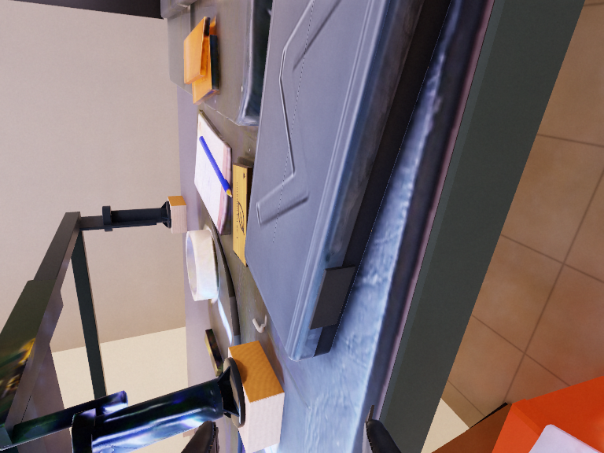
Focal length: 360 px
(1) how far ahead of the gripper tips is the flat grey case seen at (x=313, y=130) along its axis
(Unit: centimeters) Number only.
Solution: 7.4
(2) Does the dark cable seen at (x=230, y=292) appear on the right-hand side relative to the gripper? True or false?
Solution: false
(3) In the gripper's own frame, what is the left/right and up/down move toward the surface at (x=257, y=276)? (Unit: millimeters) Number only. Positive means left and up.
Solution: 25, -24
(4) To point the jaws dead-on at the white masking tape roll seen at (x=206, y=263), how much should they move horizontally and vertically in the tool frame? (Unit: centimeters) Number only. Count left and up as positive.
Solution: 11.3, -11.6
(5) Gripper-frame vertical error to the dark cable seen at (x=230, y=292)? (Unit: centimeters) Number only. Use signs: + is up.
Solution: -11.4
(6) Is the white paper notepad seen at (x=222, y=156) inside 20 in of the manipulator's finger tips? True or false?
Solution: true
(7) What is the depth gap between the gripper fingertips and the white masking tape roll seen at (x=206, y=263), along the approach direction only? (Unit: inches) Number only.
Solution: 11.9
